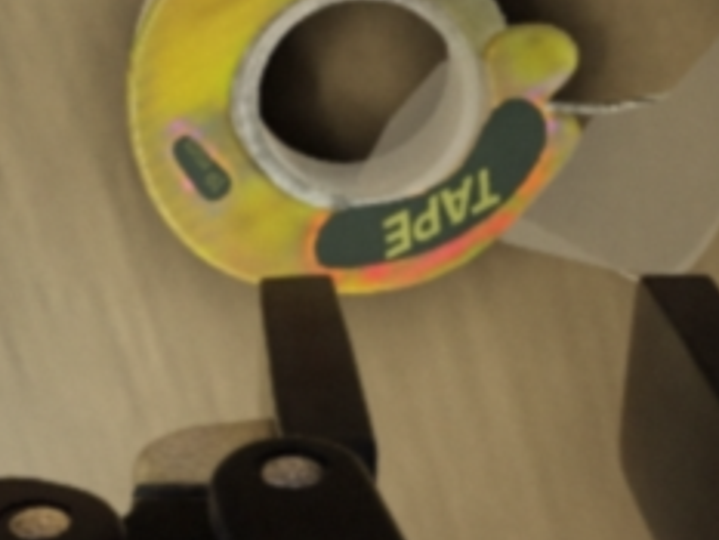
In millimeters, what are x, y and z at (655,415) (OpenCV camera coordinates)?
(28, 14, 164)

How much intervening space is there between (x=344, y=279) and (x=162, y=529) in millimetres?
92

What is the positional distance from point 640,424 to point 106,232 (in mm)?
86

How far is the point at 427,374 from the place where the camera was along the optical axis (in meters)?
0.24

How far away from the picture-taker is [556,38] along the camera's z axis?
208 millimetres

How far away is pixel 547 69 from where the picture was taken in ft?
0.69

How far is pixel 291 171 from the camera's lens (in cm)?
21.2

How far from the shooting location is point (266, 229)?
0.21 m

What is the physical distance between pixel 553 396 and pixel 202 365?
50 mm

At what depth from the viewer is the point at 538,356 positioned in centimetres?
24.1

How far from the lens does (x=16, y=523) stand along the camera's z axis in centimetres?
11.7

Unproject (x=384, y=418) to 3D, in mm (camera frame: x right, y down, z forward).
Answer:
(3, 21, 242)

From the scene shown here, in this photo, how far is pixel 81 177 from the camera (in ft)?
0.73
